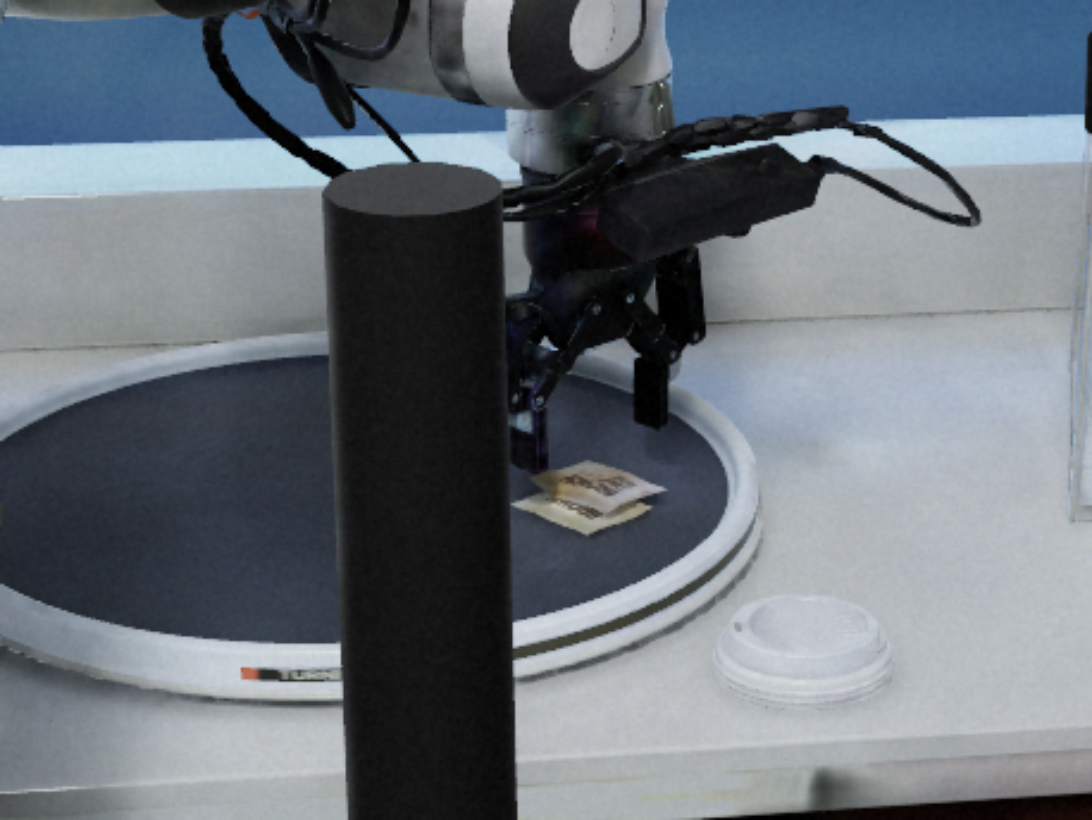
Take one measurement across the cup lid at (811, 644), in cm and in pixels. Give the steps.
True span ≈ 8.9 cm
Edge pixels: (715, 644), (891, 644)
Apparent span = 891 - 715 = 176 px
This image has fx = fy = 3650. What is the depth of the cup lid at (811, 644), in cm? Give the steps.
Depth = focal length · true span / apparent span = 3650 · 8.9 / 176 = 184.6 cm
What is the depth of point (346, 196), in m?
0.707
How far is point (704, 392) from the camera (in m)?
2.220
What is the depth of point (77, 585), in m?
1.885
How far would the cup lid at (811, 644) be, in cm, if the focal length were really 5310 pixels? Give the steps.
Depth = focal length · true span / apparent span = 5310 · 8.9 / 176 = 268.5 cm
